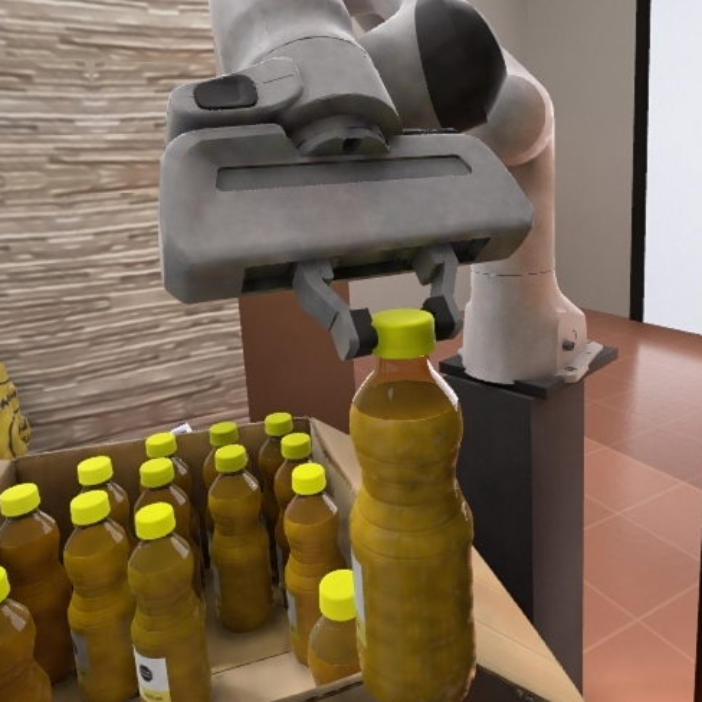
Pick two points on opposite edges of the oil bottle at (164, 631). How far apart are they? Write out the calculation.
True size: about 6.1 cm
Opposite edges: (131, 635), (204, 627)
Size in the image = sqrt((204 - 131)^2 + (635 - 627)^2) = 73 px
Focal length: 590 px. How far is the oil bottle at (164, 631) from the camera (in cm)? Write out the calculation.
Depth = focal length * true size / size in the image = 590 * 6.1 / 73 = 49.3 cm
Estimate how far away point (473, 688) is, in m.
0.553
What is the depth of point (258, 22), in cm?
33.6
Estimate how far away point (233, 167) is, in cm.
28.8
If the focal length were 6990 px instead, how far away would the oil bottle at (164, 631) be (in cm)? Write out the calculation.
Depth = focal length * true size / size in the image = 6990 * 6.1 / 73 = 584.1 cm
